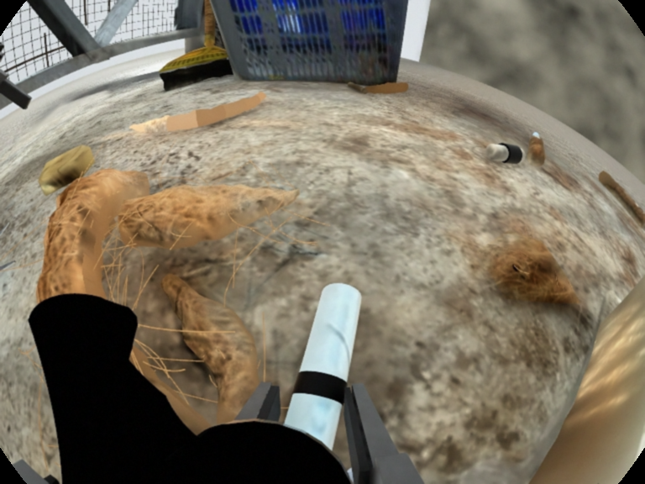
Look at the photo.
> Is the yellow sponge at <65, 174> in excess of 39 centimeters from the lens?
no
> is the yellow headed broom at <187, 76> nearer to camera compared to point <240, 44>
no
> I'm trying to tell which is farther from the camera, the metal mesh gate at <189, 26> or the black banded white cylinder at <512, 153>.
metal mesh gate
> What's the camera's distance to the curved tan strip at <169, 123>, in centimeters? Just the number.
26.9
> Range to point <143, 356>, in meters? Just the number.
0.069
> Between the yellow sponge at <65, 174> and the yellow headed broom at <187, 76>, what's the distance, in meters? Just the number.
0.466
